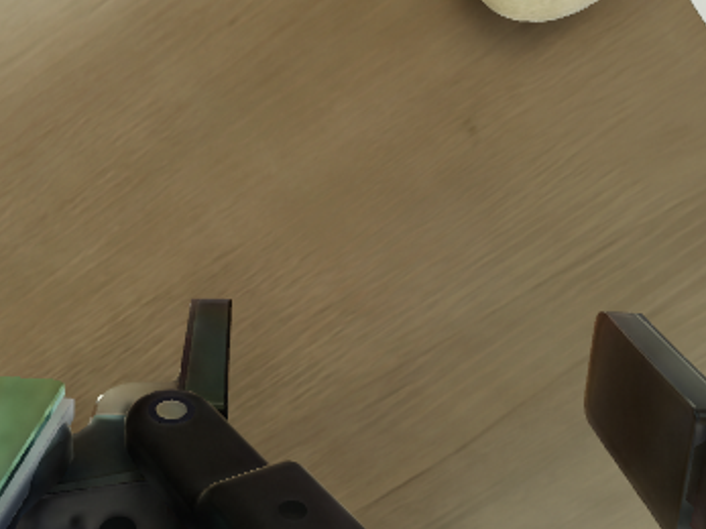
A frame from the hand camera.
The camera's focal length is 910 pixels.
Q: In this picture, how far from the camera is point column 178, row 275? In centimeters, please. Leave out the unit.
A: 28.1
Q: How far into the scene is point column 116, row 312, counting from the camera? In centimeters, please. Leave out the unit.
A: 28.3
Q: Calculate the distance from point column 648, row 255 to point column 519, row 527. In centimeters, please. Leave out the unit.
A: 10.2
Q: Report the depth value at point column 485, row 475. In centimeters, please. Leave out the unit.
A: 31.5
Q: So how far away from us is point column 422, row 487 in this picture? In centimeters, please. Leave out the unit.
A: 31.5
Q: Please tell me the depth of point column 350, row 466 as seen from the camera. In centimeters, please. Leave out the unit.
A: 31.0
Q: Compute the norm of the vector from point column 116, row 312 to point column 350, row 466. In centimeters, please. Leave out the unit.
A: 9.4
